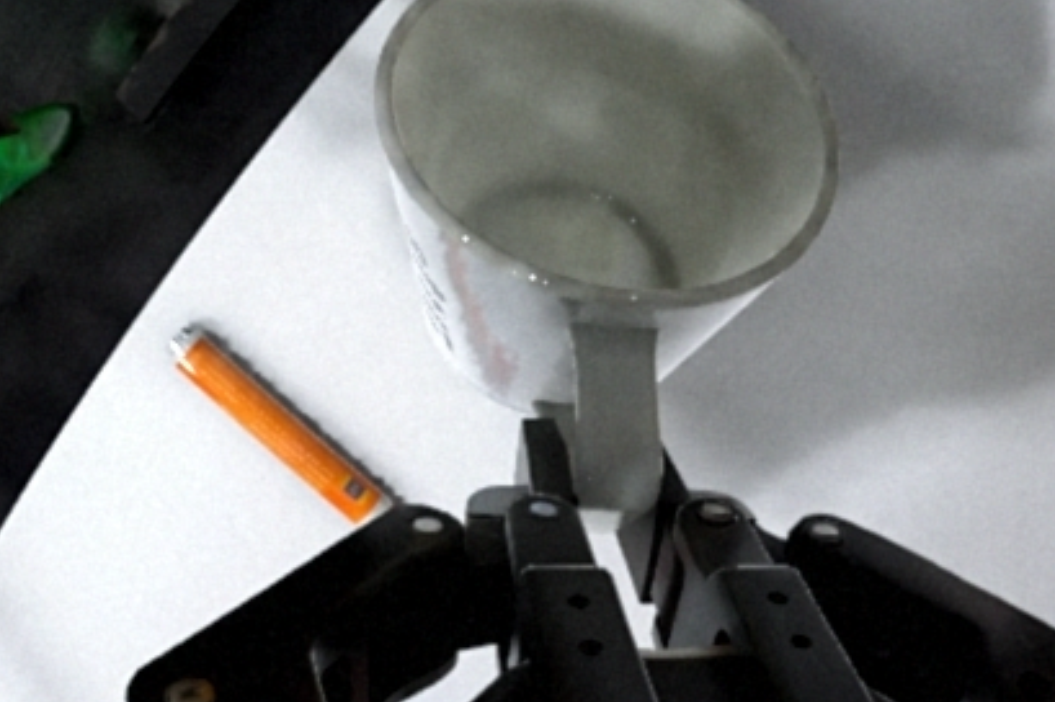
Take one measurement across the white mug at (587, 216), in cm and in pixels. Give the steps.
Real span ≈ 7.9 cm
Endpoints: (374, 86), (739, 309)
Span in pixels = sqrt((739 - 374)^2 + (309 - 86)^2) = 428 px
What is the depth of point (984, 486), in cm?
27.2
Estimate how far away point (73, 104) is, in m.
1.019
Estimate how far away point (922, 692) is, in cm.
10.7
